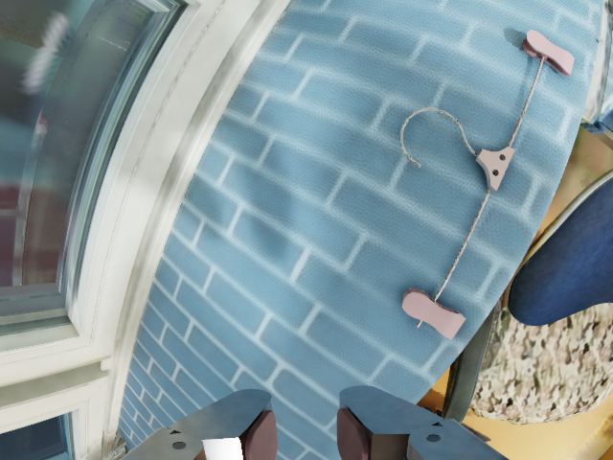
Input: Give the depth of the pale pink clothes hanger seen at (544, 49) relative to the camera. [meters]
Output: 0.161
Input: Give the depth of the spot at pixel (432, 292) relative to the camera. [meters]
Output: 0.219
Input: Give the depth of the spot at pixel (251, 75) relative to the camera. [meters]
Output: 0.288
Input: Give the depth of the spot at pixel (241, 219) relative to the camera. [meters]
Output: 0.289
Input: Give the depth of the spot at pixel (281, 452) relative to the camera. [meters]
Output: 0.273
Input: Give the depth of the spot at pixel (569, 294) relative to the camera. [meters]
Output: 0.309
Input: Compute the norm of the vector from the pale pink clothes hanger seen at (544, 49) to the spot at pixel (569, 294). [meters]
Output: 0.342
